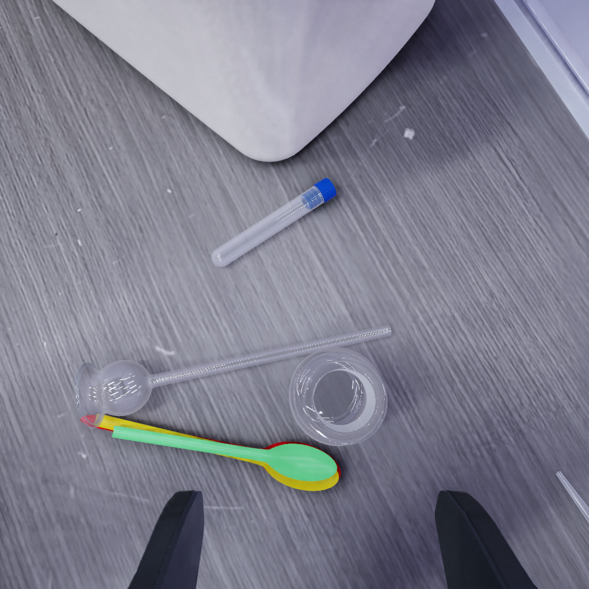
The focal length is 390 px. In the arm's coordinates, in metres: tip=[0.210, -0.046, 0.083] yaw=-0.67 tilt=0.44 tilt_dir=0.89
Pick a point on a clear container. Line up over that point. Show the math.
Clear container: pixel (336, 386)
Where the gripper would land: (306, 449)
Gap right in the picture ≈ 0.017 m
Gap up in the picture ≈ 0.033 m
Picture right, in the arm's axes = (cos(yaw), sin(yaw)) = (cos(-0.67), sin(-0.67)) = (0.784, -0.621)
Picture up, in the arm's axes = (-sin(yaw), cos(yaw)) = (0.621, 0.784)
Move = gap right · picture right + gap up · picture up = 0.017 · (0.784, -0.621) + 0.033 · (0.621, 0.784) = (0.034, 0.015) m
Goal = tip + move = (0.210, -0.046) + (0.034, 0.015) = (0.244, -0.031) m
Distance to move = √(0.034² + 0.015²) = 0.037 m
Lined up before the move (within 0.02 m)? 0.037 ≥ 0.02, so no
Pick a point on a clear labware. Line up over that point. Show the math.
Clear labware: pixel (125, 397)
Where the gripper would land: (306, 449)
Gap right in the picture ≈ -0.093 m
Gap up in the picture ≈ 0.029 m
Picture right, in the arm's axes = (cos(yaw), sin(yaw)) = (cos(-0.67), sin(-0.67)) = (0.784, -0.621)
Picture up, in the arm's axes = (-sin(yaw), cos(yaw)) = (0.621, 0.784)
Move = gap right · picture right + gap up · picture up = -0.093 · (0.784, -0.621) + 0.029 · (0.621, 0.784) = (-0.055, 0.080) m
Goal = tip + move = (0.210, -0.046) + (-0.055, 0.080) = (0.155, 0.034) m
Distance to move = √((-0.055)² + 0.080²) = 0.097 m
Lined up before the move (within 0.02 m)? 0.097 ≥ 0.02, so no
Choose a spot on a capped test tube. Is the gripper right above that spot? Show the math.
Capped test tube: pixel (293, 213)
Where the gripper would land: (306, 449)
Gap right in the picture ≈ -0.007 m
Gap up in the picture ≈ 0.136 m
Picture right, in the arm's axes = (cos(yaw), sin(yaw)) = (cos(-0.67), sin(-0.67)) = (0.784, -0.621)
Picture up, in the arm's axes = (-sin(yaw), cos(yaw)) = (0.621, 0.784)
Move = gap right · picture right + gap up · picture up = -0.007 · (0.784, -0.621) + 0.136 · (0.621, 0.784) = (0.079, 0.111) m
Goal = tip + move = (0.210, -0.046) + (0.079, 0.111) = (0.289, 0.065) m
Distance to move = √(0.079² + 0.111²) = 0.136 m
Lined up (within 0.02 m)? 0.136 ≥ 0.02, so no
